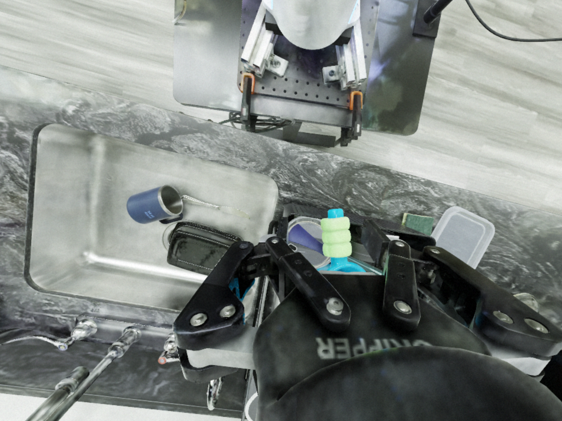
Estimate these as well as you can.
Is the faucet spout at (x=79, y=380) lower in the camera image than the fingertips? Yes.
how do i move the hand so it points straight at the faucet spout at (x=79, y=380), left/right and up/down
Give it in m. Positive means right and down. [-0.320, 0.238]
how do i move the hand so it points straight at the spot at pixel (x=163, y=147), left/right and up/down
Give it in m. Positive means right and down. [-0.316, -0.052]
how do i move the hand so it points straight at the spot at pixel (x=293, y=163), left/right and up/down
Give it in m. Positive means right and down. [-0.029, -0.016]
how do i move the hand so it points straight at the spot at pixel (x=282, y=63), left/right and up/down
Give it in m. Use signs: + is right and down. [-0.052, -0.231]
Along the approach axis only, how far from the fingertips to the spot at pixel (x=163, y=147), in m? 0.275
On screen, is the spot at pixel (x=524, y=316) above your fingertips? No.
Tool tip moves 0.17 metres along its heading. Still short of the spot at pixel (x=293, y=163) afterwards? Yes.
